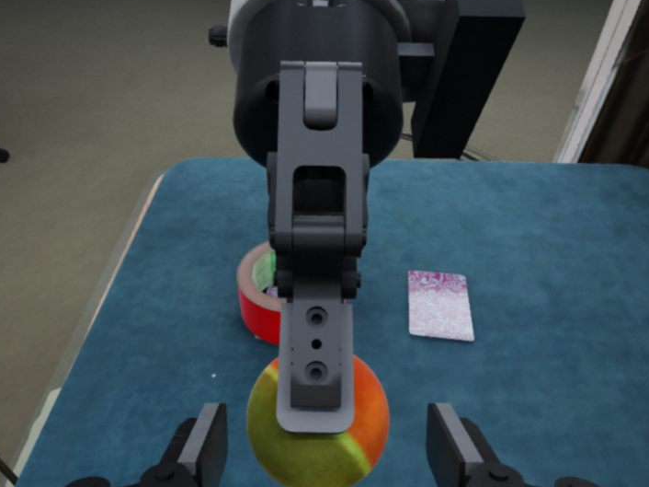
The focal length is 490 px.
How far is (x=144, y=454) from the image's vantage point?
0.361 meters

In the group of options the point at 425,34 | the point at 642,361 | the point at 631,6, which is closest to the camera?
the point at 425,34

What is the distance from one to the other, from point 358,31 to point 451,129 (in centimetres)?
7.5

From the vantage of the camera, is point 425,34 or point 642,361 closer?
point 425,34

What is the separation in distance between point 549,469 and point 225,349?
272mm

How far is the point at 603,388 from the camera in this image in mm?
415

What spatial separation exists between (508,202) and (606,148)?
0.858ft

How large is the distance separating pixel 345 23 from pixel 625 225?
530mm

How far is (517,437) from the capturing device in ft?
1.244

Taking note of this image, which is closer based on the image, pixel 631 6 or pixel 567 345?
pixel 567 345

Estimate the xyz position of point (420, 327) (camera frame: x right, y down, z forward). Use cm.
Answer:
(8.9, 7.7, 45.8)

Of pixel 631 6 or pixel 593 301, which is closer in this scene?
pixel 593 301

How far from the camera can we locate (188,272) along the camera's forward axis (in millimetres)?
512

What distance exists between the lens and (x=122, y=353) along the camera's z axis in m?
0.430

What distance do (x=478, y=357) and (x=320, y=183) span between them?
320mm

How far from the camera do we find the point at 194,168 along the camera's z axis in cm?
67.3

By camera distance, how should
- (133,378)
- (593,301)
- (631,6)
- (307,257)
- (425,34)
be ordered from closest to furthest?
(307,257), (425,34), (133,378), (593,301), (631,6)

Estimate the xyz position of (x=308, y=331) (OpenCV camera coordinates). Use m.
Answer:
(-0.005, 0.025, 0.142)

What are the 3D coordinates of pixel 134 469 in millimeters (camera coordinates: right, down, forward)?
(-137, 163, 351)

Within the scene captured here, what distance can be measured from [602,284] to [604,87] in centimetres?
35.3

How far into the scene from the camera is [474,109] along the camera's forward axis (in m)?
0.235

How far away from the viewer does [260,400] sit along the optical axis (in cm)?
15.3

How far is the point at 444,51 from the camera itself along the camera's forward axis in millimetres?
210
